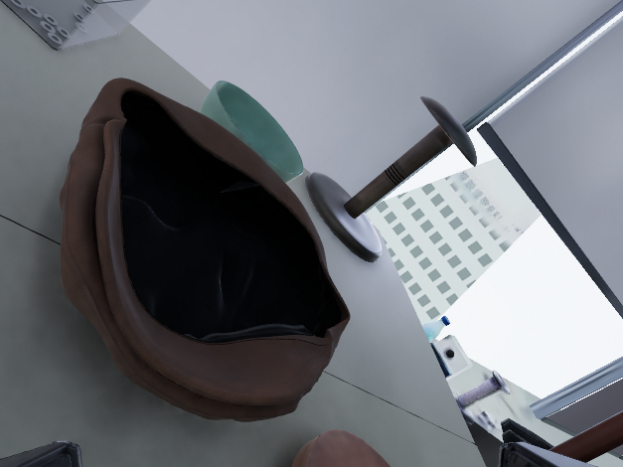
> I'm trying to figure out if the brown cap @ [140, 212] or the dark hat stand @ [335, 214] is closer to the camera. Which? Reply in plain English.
The brown cap is the nearer one.
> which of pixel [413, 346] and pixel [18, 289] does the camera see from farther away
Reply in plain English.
Pixel [413, 346], by depth.
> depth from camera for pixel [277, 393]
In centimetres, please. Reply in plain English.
Its depth is about 22 cm.
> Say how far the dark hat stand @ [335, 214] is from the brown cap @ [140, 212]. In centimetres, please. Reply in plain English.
About 40 cm, straight-line.
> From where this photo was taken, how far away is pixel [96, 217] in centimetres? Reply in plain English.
19 cm, roughly.
